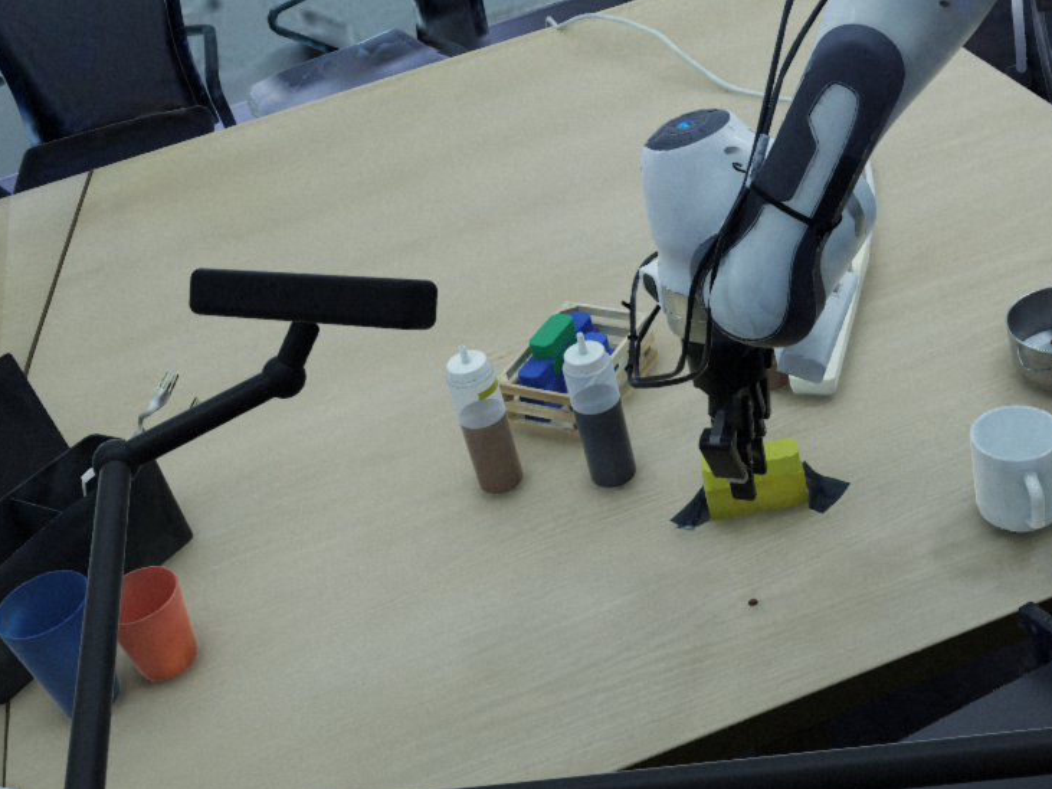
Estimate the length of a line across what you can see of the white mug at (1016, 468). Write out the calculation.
Real span ≈ 11.0 cm
Endpoints: (1015, 406), (1019, 531)
Span in pixels = √((1019 - 1015)² + (531 - 406)²) = 125 px
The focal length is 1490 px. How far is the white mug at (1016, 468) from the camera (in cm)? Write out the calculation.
Depth = focal length × real span / span in pixels = 1490 × 11.0 / 125 = 131.1 cm
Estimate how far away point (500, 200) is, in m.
2.055
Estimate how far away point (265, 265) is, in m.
2.034
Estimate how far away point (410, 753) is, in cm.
125.8
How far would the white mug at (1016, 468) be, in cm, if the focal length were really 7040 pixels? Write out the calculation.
Depth = focal length × real span / span in pixels = 7040 × 11.0 / 125 = 619.5 cm
